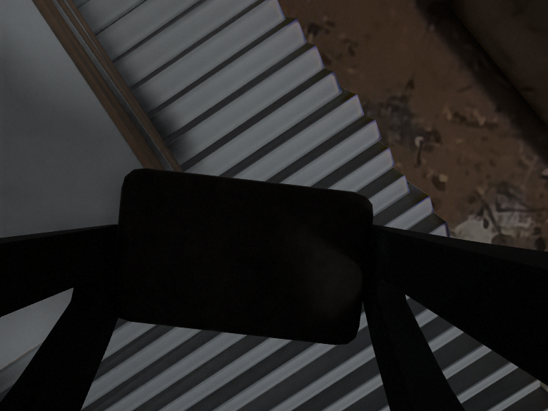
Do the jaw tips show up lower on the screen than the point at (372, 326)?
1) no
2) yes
1
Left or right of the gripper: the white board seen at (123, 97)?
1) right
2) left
2
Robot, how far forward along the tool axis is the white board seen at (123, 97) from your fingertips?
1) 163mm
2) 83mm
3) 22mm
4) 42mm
2
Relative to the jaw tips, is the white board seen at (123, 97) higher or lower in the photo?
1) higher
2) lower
1
